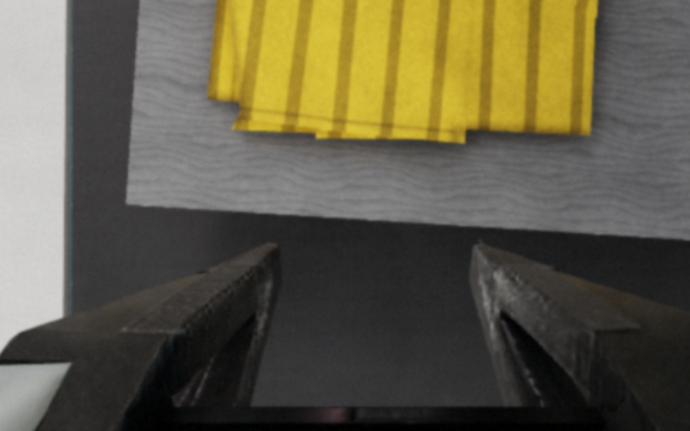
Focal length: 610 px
In this image, the spot at (84, 157) is behind the spot at (656, 178) by roughly 109 mm.
Depth-wise, of the spot at (547, 389) and the spot at (302, 152), the nearer is the spot at (547, 389).
Relative to the camera, the spot at (477, 188) sits at a depth of 349 mm.
The distance from the camera to the spot at (558, 344) is 104 mm.
The spot at (428, 140) lies at roughly 351 mm from the camera.
The Euclidean distance from the spot at (656, 178) to the spot at (547, 389) measures 264 mm.
A straight line from the spot at (302, 152) to the spot at (558, 344) would be 262 mm long.
